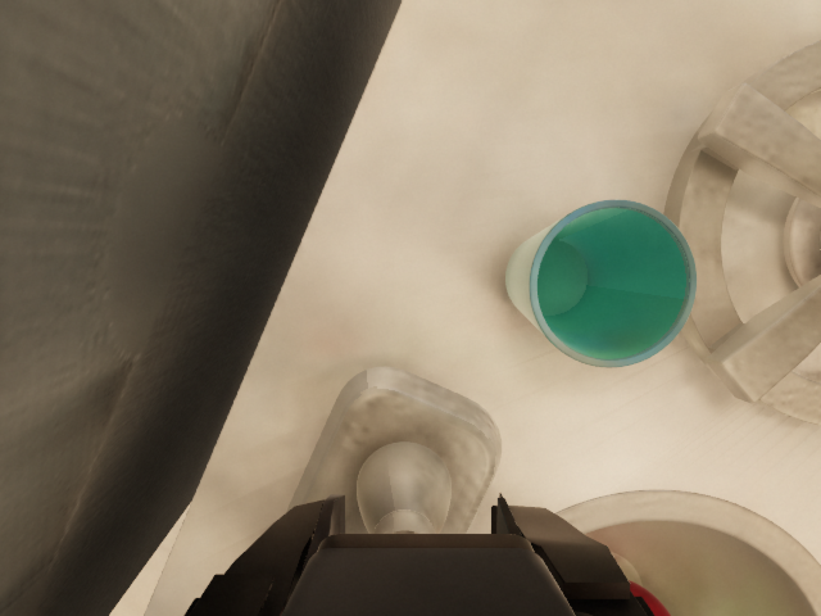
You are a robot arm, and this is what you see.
Ignoring left-right and up-down, how far ahead of the fingers along the approach axis is the tap handle? Tell me briefly.
About 13 millimetres.

What side-to-side motion aligns the claw with the teal cup? Tell me briefly.
Maybe 62 millimetres to the right.

Break down the path from the hand to the point at (220, 19) into its three gripper-frame parts. Answer in a sentence.
I'd say 68 millimetres to the left, 151 millimetres up and 63 millimetres forward.

Which ways, and how much each, should the gripper shift so its fingertips land on the point at (772, 46)? Tell me briefly.
119 millimetres to the right, 139 millimetres up and 55 millimetres forward.

